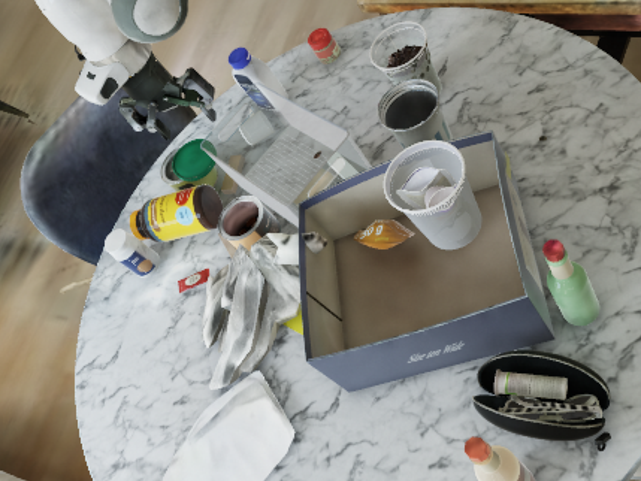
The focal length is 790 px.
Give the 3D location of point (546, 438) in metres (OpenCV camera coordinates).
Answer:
(0.264, 0.231, 0.917)

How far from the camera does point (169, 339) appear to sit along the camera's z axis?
1325mm

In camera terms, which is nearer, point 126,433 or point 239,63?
point 126,433

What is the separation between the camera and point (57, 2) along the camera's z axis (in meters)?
1.062

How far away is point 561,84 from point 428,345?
49.2 cm

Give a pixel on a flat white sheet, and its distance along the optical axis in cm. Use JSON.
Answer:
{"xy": [236, 423], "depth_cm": 117.8}

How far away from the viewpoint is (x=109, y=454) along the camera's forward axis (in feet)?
4.145

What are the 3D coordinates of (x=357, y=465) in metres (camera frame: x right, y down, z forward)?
(0.050, 0.304, 1.063)

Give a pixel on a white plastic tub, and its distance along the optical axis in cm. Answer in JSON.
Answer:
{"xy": [450, 230], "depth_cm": 110.4}

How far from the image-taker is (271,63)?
155.8 centimetres

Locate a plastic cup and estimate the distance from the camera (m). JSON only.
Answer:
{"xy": [380, 51], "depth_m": 1.284}

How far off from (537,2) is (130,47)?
0.699 m

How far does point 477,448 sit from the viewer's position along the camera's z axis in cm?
82.1

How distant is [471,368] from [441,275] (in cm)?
15.1

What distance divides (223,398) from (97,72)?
52.1cm

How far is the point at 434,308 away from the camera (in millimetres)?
1123

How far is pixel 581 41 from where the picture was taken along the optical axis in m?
1.240

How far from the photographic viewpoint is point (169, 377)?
1.286 m

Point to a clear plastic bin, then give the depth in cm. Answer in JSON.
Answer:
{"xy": [284, 148], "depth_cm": 141.8}

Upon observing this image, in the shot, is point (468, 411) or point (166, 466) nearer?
point (468, 411)
